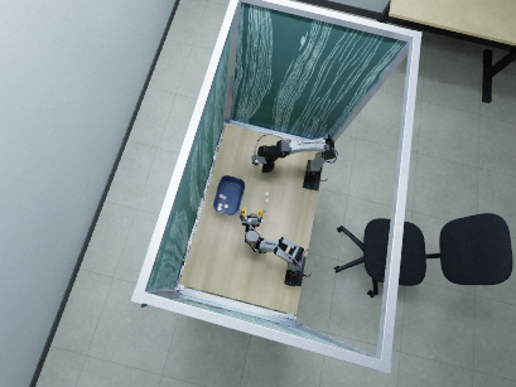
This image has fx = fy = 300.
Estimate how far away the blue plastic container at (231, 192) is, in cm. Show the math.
Physical size ≈ 24.4 cm
Opposite edges: (224, 214), (233, 176)
Size in the image = √((233 - 224)² + (214 - 176)²) = 39 px
Depth = focal length × physical size / size in the image = 300 × 24.4 / 39 = 187.7 cm
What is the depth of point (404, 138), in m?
1.072
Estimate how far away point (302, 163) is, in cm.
203.1
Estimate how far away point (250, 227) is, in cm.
168.9
